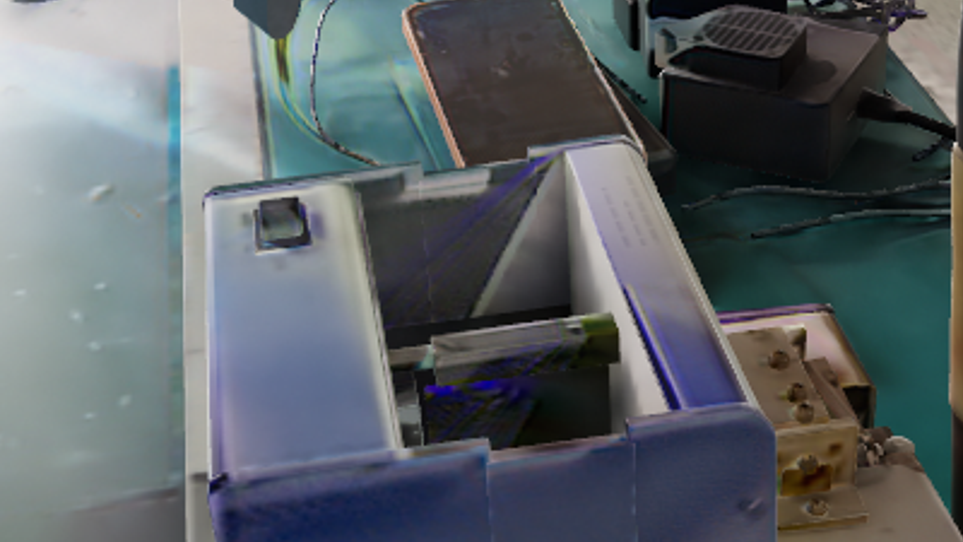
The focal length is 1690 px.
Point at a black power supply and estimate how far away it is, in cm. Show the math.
Position in the image: (713, 92)
Edges: (660, 78), (909, 110)
Apparent size = sqrt((909 - 660)^2 + (110 - 78)^2) = 251 px
Physical size: about 10.9 cm
Distance = focal length * physical size / apparent size = 1690 * 10.9 / 251 = 73.4 cm
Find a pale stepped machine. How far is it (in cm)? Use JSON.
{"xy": [504, 408], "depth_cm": 43.4}
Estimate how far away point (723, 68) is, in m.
0.72
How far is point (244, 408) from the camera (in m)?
0.39
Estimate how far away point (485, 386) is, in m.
0.43
